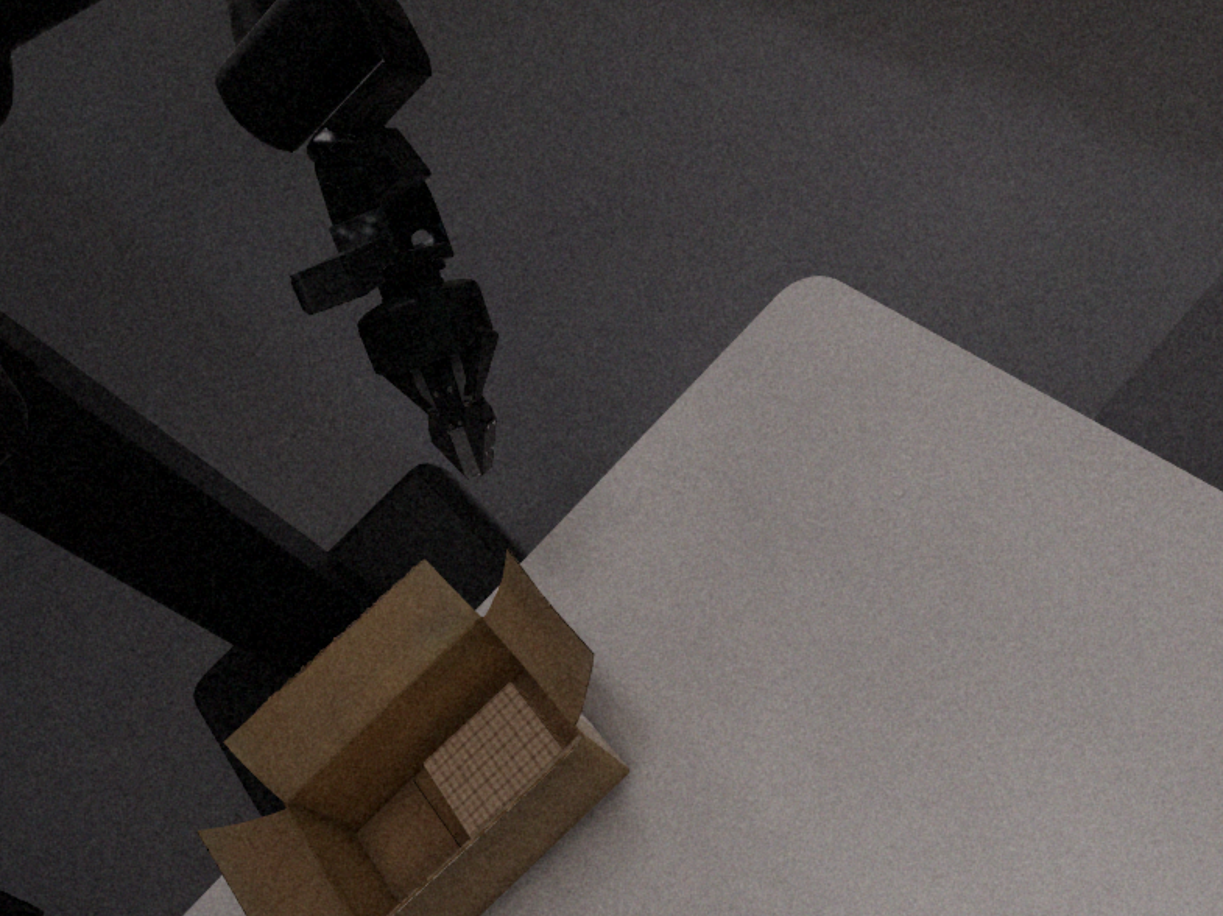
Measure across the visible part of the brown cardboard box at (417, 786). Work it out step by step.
True span ~ 23.7 cm
Opposite edges: (306, 665), (510, 886)
Span in the image = sqrt((510 - 306)**2 + (886 - 665)**2) = 301 px
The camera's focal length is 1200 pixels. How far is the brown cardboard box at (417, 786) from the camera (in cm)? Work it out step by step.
Depth = focal length * true span / span in the image = 1200 * 23.7 / 301 = 94.5 cm
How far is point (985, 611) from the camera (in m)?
0.88
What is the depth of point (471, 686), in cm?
100.7
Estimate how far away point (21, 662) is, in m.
2.61
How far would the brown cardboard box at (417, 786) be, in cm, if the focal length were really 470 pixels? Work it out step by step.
Depth = focal length * true span / span in the image = 470 * 23.7 / 301 = 37.0 cm
